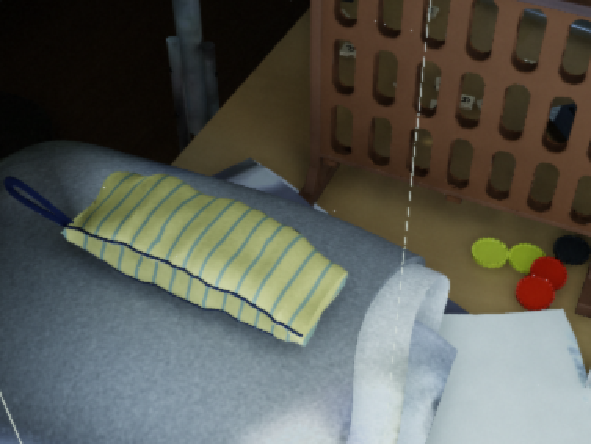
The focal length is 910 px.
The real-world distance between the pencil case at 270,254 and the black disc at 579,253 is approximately 12 inches.
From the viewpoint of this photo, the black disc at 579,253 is 30 inches away.
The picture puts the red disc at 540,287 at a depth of 29 inches.
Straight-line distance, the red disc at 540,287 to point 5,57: 73 inches.
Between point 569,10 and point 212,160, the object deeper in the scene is point 212,160.
